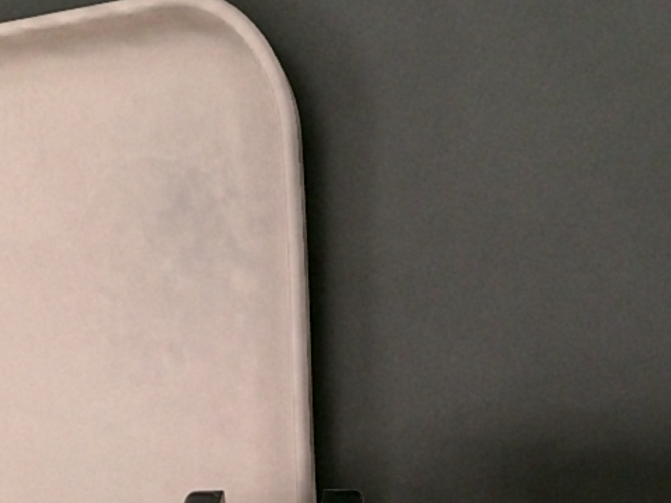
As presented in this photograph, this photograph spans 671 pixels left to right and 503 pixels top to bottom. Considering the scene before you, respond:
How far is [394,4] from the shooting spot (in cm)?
17.5

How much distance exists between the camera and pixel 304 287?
181mm

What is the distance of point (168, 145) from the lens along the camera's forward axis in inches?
8.29

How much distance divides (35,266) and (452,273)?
13.6cm

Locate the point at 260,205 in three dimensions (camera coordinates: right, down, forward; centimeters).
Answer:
(-1.8, -1.1, 19.8)

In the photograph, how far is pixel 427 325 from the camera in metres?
0.18

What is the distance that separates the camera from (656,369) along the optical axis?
15.7 cm

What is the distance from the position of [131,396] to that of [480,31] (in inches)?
5.43

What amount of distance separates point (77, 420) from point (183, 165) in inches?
3.59

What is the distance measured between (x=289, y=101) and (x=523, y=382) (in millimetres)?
76

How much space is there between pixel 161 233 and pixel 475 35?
9.7 centimetres

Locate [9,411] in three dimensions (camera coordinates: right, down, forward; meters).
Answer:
(-0.107, 0.053, 0.264)

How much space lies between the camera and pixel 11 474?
0.879 feet

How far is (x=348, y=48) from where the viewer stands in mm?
183

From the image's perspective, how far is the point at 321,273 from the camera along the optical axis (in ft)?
0.64

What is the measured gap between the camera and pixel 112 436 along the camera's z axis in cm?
23.8

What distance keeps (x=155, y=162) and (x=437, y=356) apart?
9.0cm

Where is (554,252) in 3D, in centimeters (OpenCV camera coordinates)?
(4.3, 0.0, 16.4)
